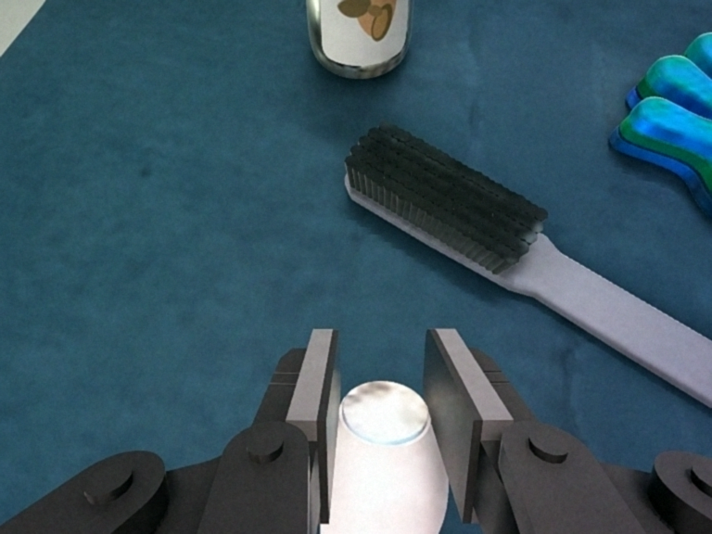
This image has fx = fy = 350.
### Hey, which is nearer the camera, the spot at (65, 349) or the spot at (73, 15)?
(a) the spot at (73, 15) (b) the spot at (65, 349)
(b)

### Is the spot at (458, 195) more distant from the camera than 100 mm?
(a) Yes (b) No
(a)

### At what distance from the camera does the spot at (387, 175) appear?
(a) 288 mm (b) 502 mm (c) 165 mm (d) 875 mm
(c)

### Depth to the spot at (220, 494), please.
(a) 43 mm (b) 29 mm (c) 63 mm (d) 93 mm
(a)

### What is the Euclidean distance between the spot at (220, 494) and the spot at (73, 15)?
(a) 162 mm (b) 115 mm (c) 324 mm (d) 229 mm
(c)

### What's the depth to the spot at (297, 54)?
(a) 666 mm (b) 385 mm (c) 1153 mm (d) 222 mm
(d)

### distance from camera to the spot at (460, 506)?
(a) 64 mm (b) 29 mm
(a)

